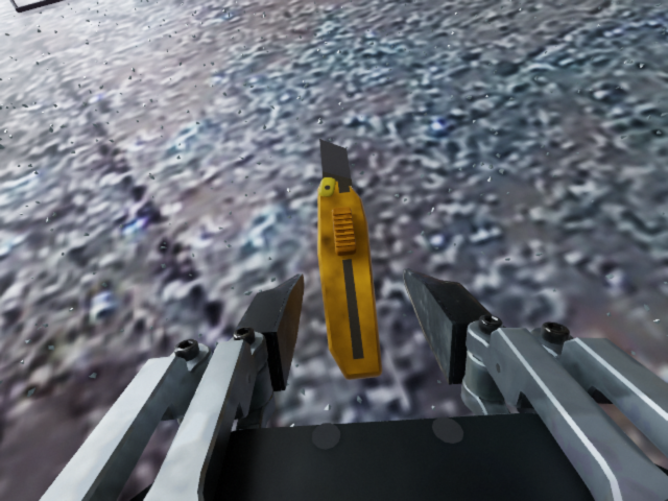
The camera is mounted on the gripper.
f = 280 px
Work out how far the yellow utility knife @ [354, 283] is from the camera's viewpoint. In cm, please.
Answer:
13.0 cm
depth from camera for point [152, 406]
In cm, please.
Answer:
4.7 cm
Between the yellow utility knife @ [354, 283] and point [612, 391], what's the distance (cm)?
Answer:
9.1 cm
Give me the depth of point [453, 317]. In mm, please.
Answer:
80 mm
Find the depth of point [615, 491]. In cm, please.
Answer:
3.1 cm
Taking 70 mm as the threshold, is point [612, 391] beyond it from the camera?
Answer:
nope
